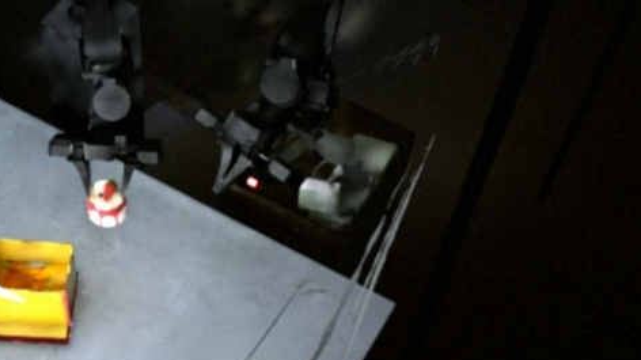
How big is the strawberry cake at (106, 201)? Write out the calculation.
Physical span ~ 7.9 cm
Endpoints: (103, 180), (110, 226)
Apparent span = sqrt((110 - 103)**2 + (226 - 180)**2) = 47 px
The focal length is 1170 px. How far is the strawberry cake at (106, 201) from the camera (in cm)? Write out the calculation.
Depth = focal length * physical span / apparent span = 1170 * 7.9 / 47 = 196.7 cm
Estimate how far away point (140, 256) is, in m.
2.042
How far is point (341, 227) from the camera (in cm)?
231.9
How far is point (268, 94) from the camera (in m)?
1.676
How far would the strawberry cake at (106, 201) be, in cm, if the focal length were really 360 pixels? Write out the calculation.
Depth = focal length * physical span / apparent span = 360 * 7.9 / 47 = 60.5 cm
